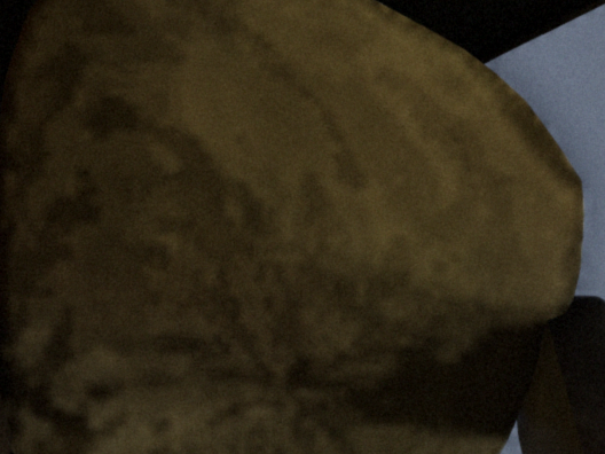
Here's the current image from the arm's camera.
[request] What's the range from the camera to the spot at pixel 377,244 in centimeters? Leave out the unit.
[reply] 12
[request] What's the range from the camera to the spot at pixel 421,236 in centimeters? Leave out the unit.
[reply] 12
[request] What's the range from the camera to the spot at pixel 393,449 in centimeters? Leave out the unit.
[reply] 15
[request] What's the range from the camera to the spot at pixel 190,292 in centimeters? Leave out the unit.
[reply] 13
[request] What's the range from the camera to the spot at pixel 332,433 in centimeters? Leave out the unit.
[reply] 15
[request] What's the range from the camera to the spot at pixel 138,439 in centimeters? Leave out the unit.
[reply] 15
[request] Does the gap between the lens and the spot at pixel 572,134 exceed 10 cm? Answer yes or no.
[reply] Yes
